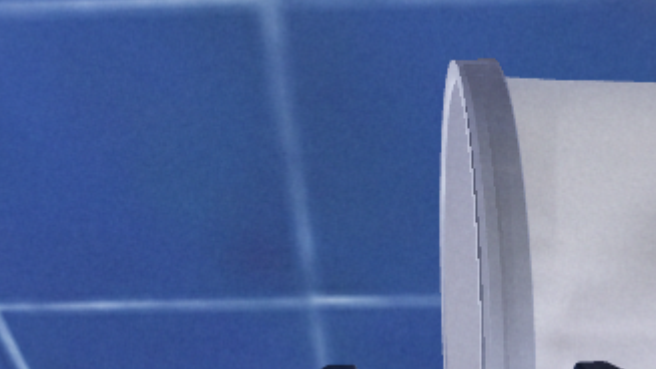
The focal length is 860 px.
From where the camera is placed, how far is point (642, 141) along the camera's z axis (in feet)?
0.503

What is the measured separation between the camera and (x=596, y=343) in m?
0.138

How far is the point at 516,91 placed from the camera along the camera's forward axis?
0.553 ft

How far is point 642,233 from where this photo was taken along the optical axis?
142 millimetres

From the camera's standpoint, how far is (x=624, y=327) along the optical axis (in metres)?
0.138

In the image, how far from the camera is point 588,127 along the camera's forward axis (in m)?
0.157
